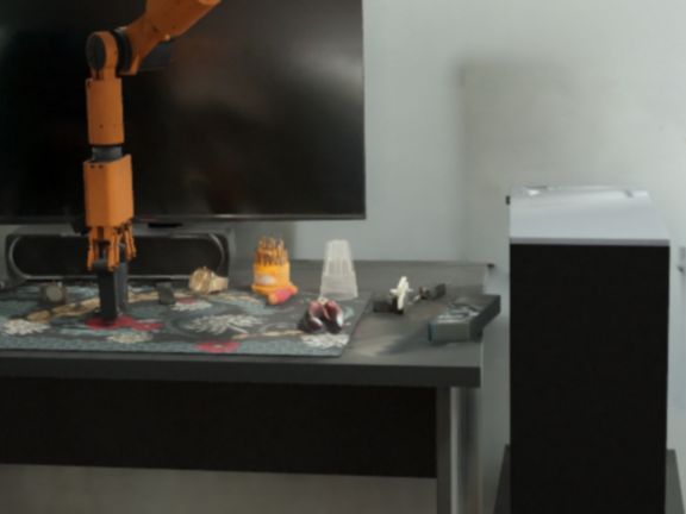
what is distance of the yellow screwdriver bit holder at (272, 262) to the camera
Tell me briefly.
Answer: I'd say 226 cm.
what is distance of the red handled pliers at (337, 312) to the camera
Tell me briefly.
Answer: I'd say 206 cm.
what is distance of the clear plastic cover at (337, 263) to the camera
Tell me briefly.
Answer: I'd say 222 cm.
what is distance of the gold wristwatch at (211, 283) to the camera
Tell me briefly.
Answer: I'd say 226 cm.
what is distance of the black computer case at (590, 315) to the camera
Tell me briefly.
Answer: I'd say 194 cm.
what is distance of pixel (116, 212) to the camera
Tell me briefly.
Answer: I'd say 206 cm.
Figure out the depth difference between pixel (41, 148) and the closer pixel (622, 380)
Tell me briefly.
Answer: That's about 43 cm.
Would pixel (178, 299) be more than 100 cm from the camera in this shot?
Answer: yes
